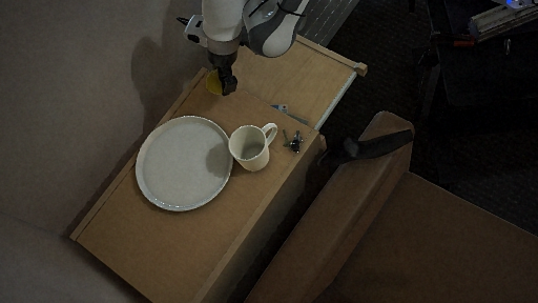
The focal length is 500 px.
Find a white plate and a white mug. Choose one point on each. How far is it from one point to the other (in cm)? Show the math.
White plate: pixel (179, 167), depth ≈ 130.0 cm
White mug: pixel (246, 149), depth ≈ 128.8 cm
Offset in the image plane ≈ 18.2 cm
Depth offset = 130.0 - 128.8 = 1.2 cm
Total distance = √(offset in the image plane² + depth offset²) = √(18.2² + 1.2²) = 18.2 cm
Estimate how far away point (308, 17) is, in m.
1.772
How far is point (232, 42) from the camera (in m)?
1.126
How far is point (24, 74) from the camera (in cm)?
105.8
